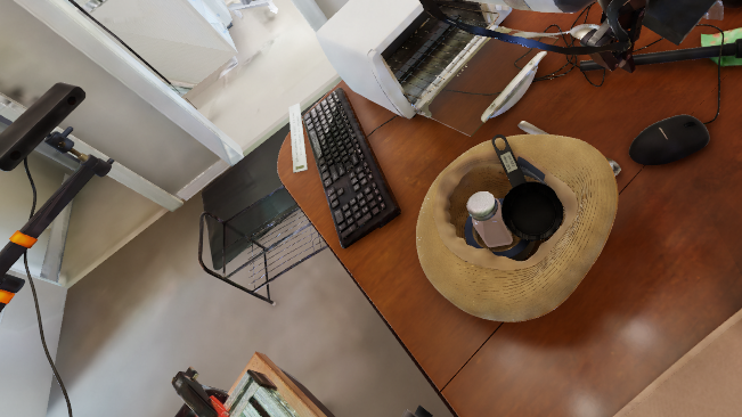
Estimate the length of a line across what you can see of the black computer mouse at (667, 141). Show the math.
Actual size ~ 6.5 cm
Edge pixels: (659, 120), (675, 160)
Size in pixels = sqrt((675 - 659)**2 + (160 - 120)**2) = 43 px
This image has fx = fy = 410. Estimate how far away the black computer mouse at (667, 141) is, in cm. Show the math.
Depth = focal length * actual size / size in pixels = 410 * 6.5 / 43 = 62.0 cm
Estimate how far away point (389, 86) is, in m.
0.812
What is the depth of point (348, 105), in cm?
101.4
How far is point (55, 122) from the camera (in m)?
0.681
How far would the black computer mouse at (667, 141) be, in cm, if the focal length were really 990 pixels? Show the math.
Depth = focal length * actual size / size in pixels = 990 * 6.5 / 43 = 149.7 cm
